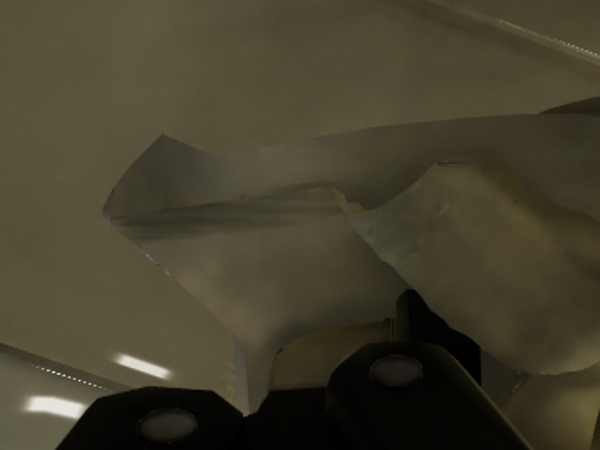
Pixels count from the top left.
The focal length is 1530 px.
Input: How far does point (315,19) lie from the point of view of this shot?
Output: 23 cm
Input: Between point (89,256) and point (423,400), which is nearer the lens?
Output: point (423,400)
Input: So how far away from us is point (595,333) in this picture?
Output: 13 cm
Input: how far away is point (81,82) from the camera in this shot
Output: 24 cm
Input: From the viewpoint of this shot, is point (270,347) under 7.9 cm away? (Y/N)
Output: N
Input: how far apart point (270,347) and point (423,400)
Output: 3 cm
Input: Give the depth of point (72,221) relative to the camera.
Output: 25 cm
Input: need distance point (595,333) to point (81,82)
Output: 12 cm
